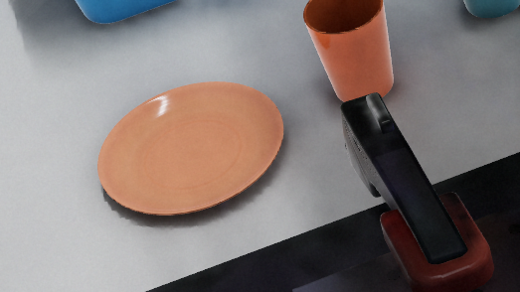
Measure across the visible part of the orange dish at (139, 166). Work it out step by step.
Actual span ≈ 9.9 cm
Opposite edges: (99, 178), (282, 117)
Span in the image = √((282 − 99)² + (178 − 117)²) = 193 px
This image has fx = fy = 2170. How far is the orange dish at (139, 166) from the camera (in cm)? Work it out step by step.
Depth = focal length × actual span / span in the image = 2170 × 9.9 / 193 = 111.3 cm
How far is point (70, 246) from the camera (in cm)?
109.7
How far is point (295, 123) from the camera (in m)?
1.120
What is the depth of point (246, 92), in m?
1.134
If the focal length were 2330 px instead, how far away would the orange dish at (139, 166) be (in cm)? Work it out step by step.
Depth = focal length × actual span / span in the image = 2330 × 9.9 / 193 = 119.5 cm
